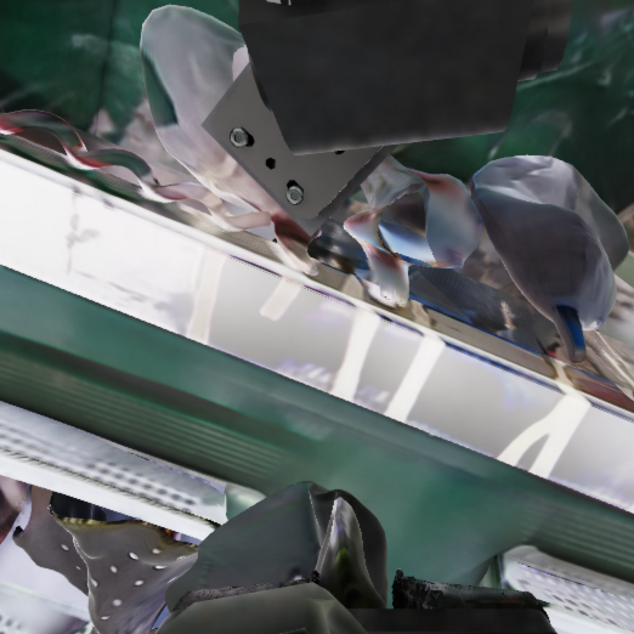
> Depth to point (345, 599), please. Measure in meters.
Around 0.137 meters.
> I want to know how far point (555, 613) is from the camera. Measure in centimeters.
32.3 centimeters.
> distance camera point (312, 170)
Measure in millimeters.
Maybe 288 millimeters.
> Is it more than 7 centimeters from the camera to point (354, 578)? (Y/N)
Y
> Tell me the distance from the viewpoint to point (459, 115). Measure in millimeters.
It's roughly 155 millimeters from the lens.
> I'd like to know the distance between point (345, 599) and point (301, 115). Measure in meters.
Approximately 0.135 meters.
